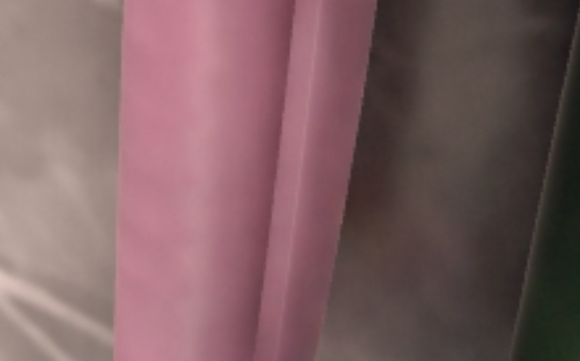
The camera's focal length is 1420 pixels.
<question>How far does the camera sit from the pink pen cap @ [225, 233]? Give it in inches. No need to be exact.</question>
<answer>4</answer>
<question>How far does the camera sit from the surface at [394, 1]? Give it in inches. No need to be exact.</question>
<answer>4</answer>
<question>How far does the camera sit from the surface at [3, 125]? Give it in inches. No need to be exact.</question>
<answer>4</answer>
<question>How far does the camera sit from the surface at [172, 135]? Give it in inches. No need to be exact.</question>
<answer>4</answer>
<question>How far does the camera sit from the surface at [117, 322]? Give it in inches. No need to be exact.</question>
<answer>4</answer>
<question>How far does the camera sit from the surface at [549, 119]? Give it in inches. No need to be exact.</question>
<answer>5</answer>
